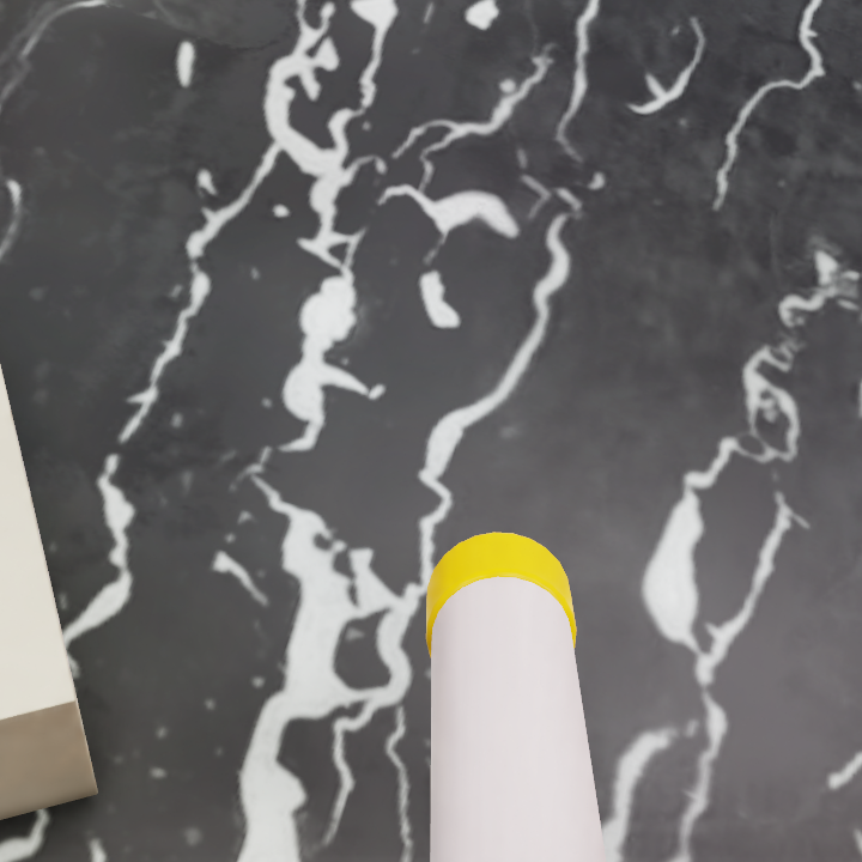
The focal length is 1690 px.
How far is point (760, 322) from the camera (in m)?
0.308
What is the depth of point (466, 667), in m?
0.136
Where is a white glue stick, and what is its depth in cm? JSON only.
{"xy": [516, 794], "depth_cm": 11.8}
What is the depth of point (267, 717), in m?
0.264
